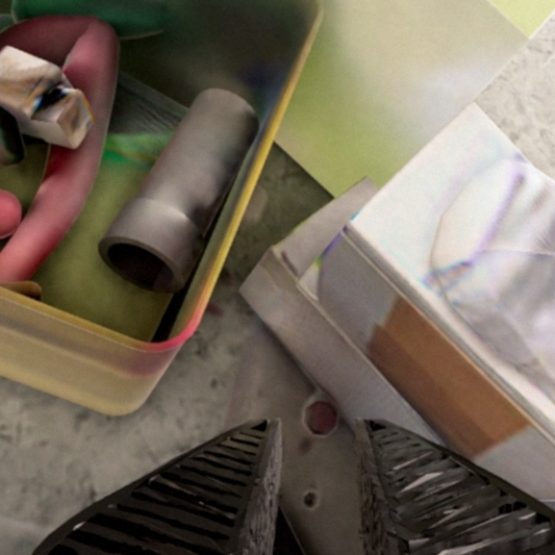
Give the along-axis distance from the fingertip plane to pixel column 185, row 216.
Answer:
0.082 m.
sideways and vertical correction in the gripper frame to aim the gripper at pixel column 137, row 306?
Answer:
Left: 0.060 m and down: 0.012 m.
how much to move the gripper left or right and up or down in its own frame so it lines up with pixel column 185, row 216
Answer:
Left: 0.040 m and up: 0.021 m.
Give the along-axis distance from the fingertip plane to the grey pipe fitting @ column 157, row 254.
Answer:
0.072 m.
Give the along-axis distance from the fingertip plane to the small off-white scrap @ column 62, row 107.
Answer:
0.083 m.
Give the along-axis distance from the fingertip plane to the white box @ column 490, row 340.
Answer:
0.045 m.
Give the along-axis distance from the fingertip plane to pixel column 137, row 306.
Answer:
0.094 m.
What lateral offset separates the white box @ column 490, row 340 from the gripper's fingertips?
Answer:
Right: 0.044 m.
